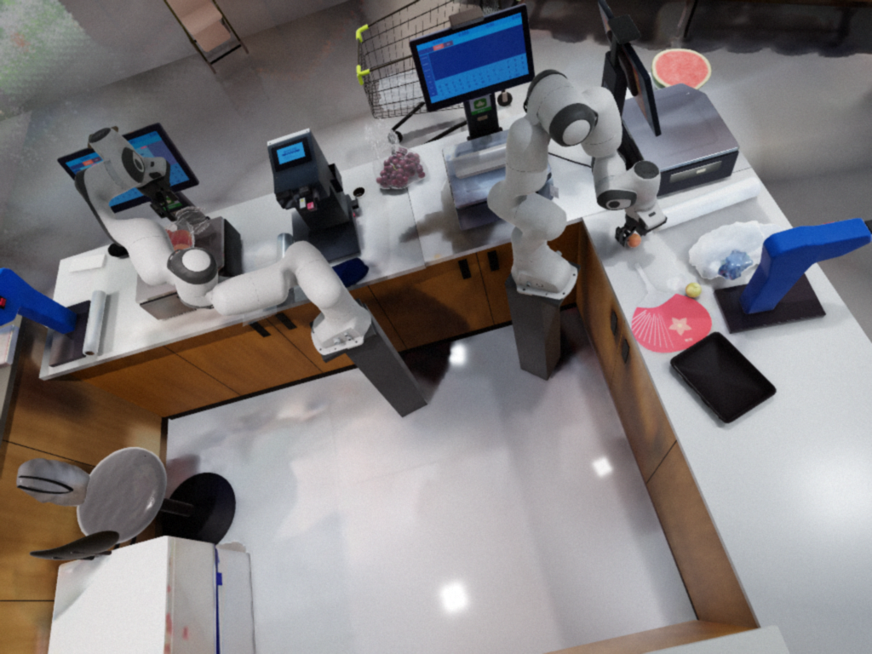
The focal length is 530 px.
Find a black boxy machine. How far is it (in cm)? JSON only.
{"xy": [309, 182], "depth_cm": 176.3}
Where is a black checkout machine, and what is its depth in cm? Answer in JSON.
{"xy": [502, 42], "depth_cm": 172.8}
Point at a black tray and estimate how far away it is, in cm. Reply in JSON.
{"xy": [708, 369], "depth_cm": 158.3}
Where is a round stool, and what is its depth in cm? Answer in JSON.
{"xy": [160, 479], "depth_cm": 210.1}
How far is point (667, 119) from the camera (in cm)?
185.3
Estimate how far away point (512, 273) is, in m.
1.84
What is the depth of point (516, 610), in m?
2.11
